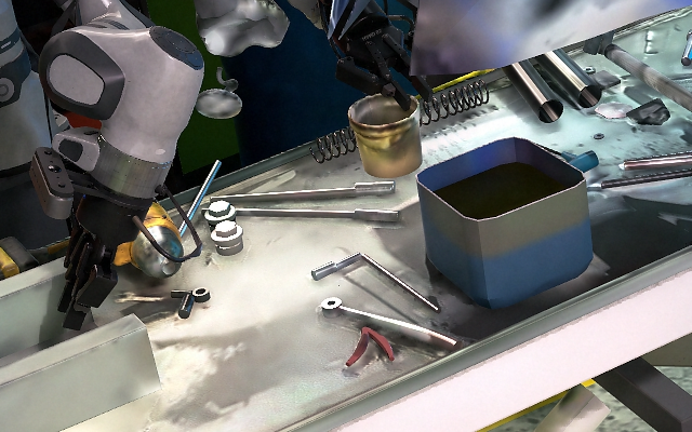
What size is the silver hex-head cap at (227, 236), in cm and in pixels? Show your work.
Actual size ≈ 4.3 cm
Edge pixels: (227, 221), (227, 255)
Size in the image = 255 − 221 = 34 px
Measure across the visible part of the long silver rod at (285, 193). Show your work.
Actual size ≈ 24.3 cm
Edge pixels: (209, 199), (395, 186)
Size in the image = √((395 − 209)² + (199 − 186)²) = 186 px
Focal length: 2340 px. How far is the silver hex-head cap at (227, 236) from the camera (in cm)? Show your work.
Distance = focal length × actual size ÷ size in the image = 2340 × 4.3 ÷ 34 = 295.9 cm
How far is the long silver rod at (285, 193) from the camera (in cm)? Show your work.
Distance = focal length × actual size ÷ size in the image = 2340 × 24.3 ÷ 186 = 305.7 cm
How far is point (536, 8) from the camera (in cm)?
259.4
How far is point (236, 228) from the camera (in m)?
2.89
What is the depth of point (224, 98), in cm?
278.6
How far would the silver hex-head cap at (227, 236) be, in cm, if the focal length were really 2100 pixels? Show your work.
Distance = focal length × actual size ÷ size in the image = 2100 × 4.3 ÷ 34 = 265.6 cm
